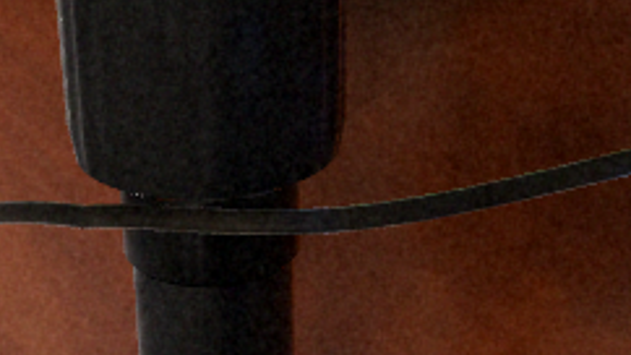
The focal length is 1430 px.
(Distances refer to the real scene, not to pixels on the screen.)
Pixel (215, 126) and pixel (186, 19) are 1 cm apart.
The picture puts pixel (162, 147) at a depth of 15 cm.
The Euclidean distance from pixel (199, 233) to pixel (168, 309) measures 1 cm.
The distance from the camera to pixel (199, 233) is 15 cm.
